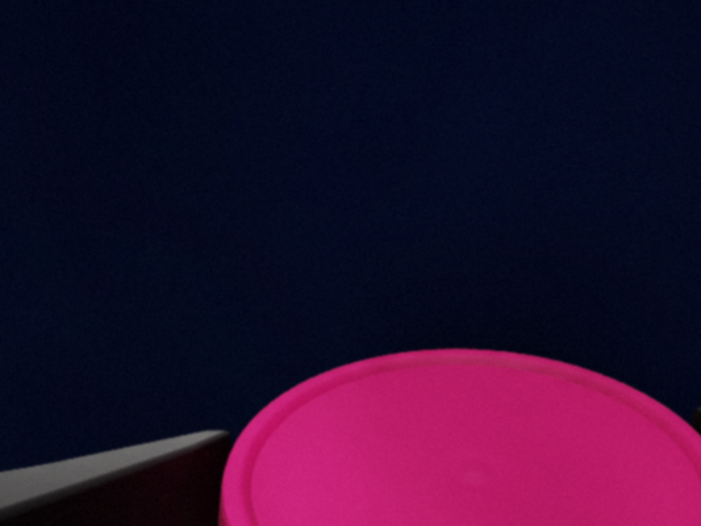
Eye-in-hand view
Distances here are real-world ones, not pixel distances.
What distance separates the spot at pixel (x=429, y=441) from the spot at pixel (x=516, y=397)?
About 11 mm
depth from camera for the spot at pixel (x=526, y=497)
About 74 mm
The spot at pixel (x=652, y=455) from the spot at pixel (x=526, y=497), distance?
About 13 mm
